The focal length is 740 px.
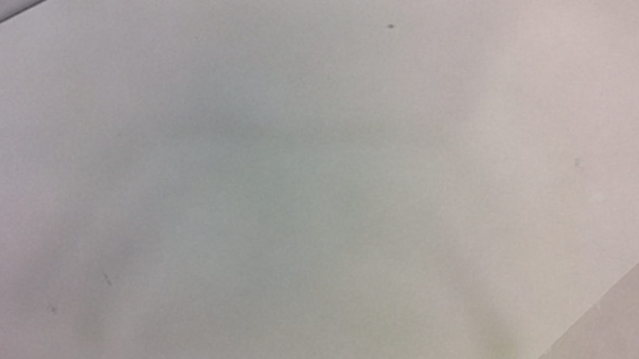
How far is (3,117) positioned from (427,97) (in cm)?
18.7

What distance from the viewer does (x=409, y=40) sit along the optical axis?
12.88 inches

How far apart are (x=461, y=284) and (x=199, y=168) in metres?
0.11

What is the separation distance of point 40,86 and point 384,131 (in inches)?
6.32

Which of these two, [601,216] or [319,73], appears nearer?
[601,216]

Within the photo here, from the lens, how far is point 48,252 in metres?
0.27

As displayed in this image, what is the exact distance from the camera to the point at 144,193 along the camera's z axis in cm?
28.7

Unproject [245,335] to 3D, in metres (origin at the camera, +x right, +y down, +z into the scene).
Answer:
(-0.025, 0.052, 0.245)

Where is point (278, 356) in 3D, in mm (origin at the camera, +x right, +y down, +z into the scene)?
(-13, 57, 239)

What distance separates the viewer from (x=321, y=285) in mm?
254

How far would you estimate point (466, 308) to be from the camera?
0.797 ft

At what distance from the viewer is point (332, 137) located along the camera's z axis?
296 mm

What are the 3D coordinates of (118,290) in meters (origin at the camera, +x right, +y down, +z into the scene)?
(-0.072, 0.040, 0.261)

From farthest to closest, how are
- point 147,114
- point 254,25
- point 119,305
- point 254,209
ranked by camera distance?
1. point 254,25
2. point 147,114
3. point 254,209
4. point 119,305

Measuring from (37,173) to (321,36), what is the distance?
0.451ft

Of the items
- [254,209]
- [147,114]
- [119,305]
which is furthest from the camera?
[147,114]

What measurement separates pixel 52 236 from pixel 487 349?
16.4 centimetres

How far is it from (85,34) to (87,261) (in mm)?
135

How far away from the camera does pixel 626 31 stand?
31.6cm

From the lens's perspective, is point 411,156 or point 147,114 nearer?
point 411,156

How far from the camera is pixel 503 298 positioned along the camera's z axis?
0.800 feet

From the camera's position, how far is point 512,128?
28.9cm

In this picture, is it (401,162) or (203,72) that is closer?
(401,162)
